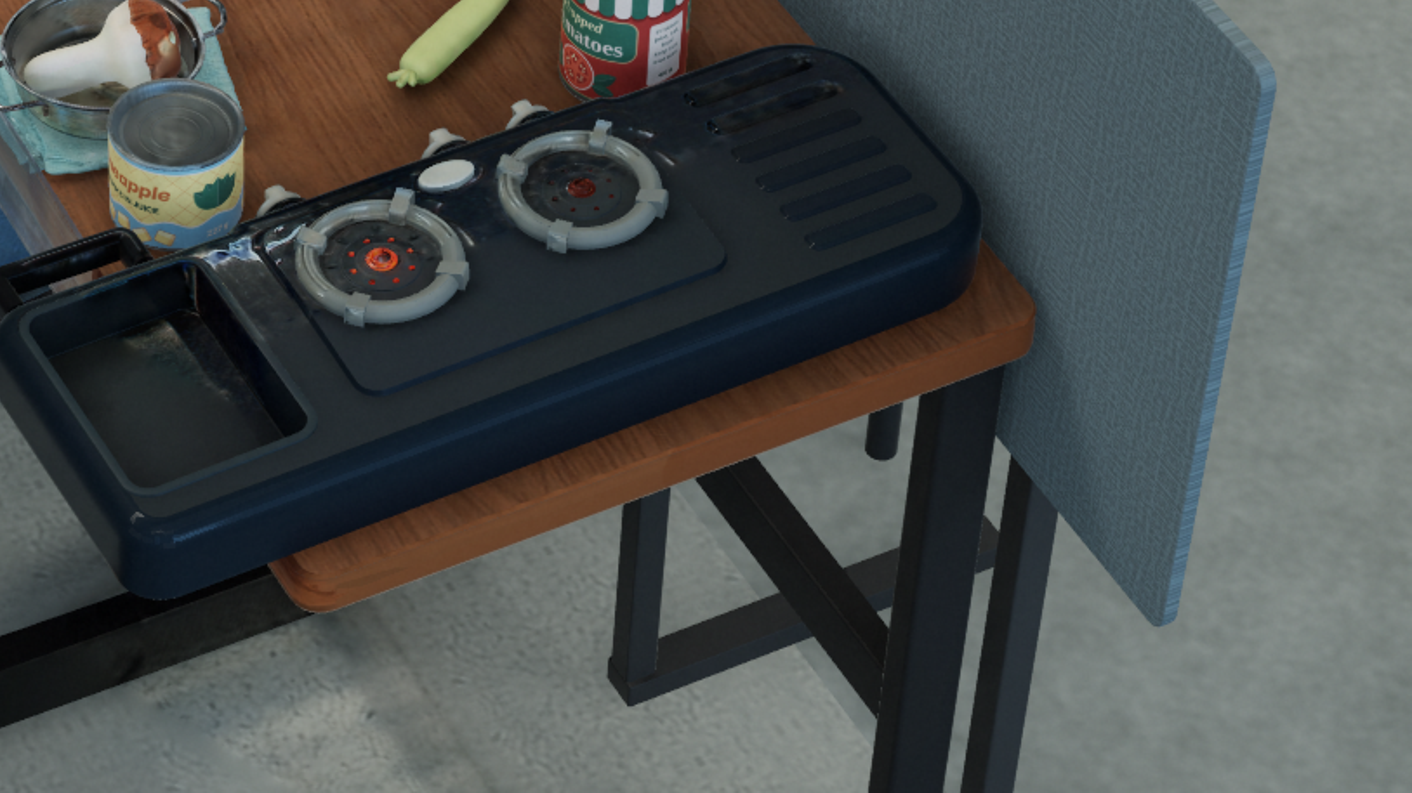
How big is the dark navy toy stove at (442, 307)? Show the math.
True size ≈ 47.8 cm
Edges: (33, 451), (930, 137)
Apparent size = sqrt((930 - 33)^2 + (451 - 137)^2) = 950 px
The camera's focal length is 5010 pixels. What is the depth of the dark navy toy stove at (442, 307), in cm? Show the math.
Distance from the camera = focal length * true size / apparent size = 5010 * 47.8 / 950 = 252.1 cm
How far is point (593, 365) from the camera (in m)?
2.354
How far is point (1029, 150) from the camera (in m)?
2.429
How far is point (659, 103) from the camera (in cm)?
248.8
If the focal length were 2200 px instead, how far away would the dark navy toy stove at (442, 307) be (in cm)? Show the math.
Distance from the camera = focal length * true size / apparent size = 2200 * 47.8 / 950 = 110.7 cm
